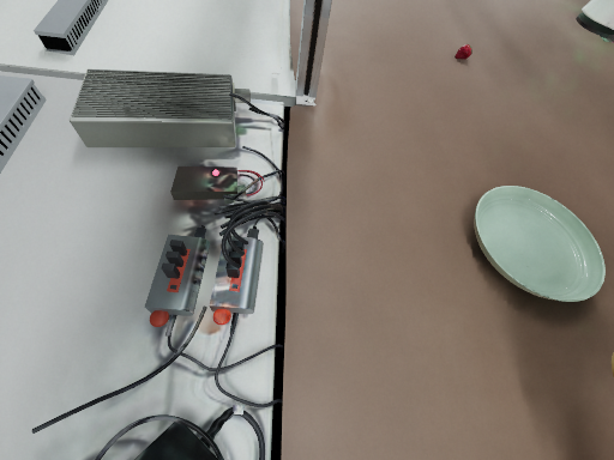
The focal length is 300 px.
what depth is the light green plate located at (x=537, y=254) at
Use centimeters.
46.6 cm
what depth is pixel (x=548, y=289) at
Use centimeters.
43.8 cm
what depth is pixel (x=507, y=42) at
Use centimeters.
84.6 cm
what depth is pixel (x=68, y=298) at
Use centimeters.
35.9 cm
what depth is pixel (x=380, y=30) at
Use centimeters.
77.9 cm
